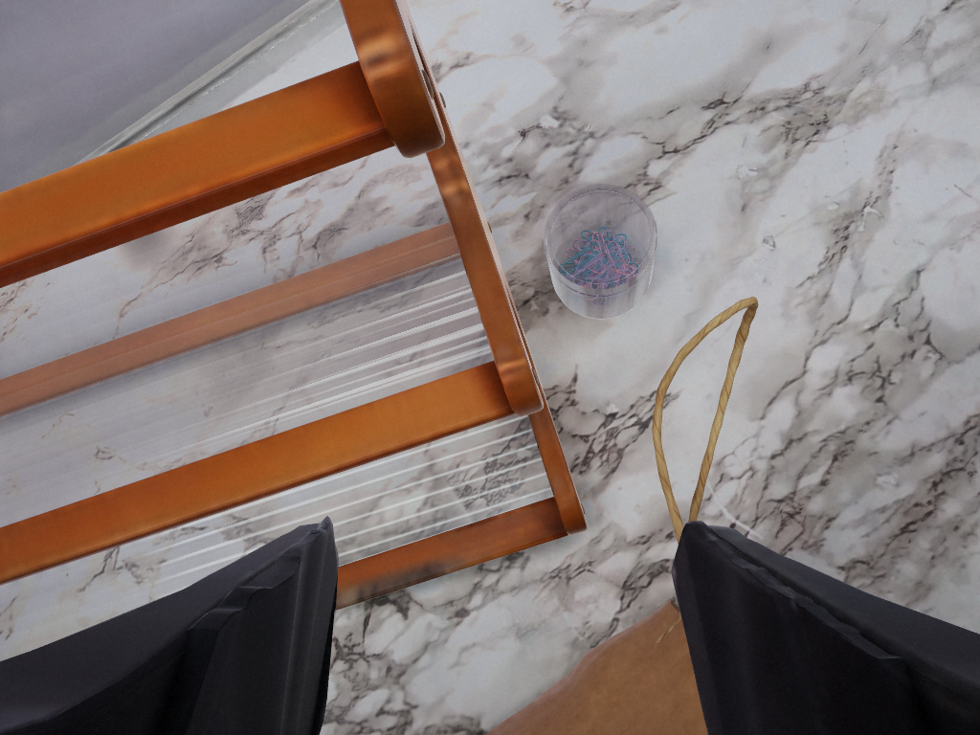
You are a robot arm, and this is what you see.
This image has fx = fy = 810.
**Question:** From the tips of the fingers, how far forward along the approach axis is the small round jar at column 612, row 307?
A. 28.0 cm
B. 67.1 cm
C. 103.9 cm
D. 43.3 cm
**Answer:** A

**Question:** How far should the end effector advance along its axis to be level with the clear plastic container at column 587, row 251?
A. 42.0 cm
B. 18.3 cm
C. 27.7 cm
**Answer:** C

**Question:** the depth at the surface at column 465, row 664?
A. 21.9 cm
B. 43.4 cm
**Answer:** B

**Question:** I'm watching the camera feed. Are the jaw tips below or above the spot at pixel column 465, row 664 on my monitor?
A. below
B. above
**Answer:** B

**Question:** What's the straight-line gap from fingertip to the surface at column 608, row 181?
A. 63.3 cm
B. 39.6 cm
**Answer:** B

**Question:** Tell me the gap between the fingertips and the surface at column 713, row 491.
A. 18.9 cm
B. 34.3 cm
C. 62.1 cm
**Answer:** B

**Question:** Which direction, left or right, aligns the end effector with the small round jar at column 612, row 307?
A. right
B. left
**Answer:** A

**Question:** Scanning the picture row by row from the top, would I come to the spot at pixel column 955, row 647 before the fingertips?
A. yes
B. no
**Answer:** B

